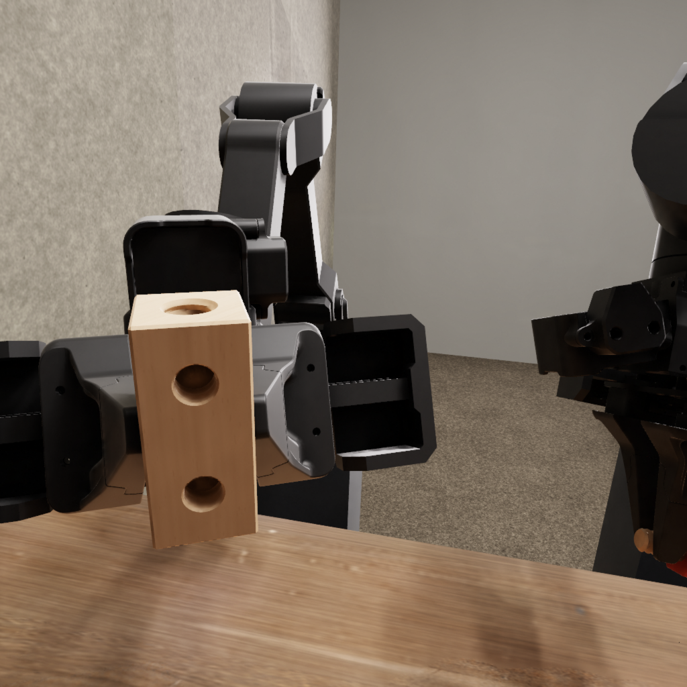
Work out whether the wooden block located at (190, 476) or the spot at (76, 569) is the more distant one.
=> spot at (76, 569)
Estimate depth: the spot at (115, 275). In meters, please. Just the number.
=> 1.133
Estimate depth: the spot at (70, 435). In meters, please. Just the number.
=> 0.191
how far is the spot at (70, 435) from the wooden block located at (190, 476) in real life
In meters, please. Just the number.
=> 0.076
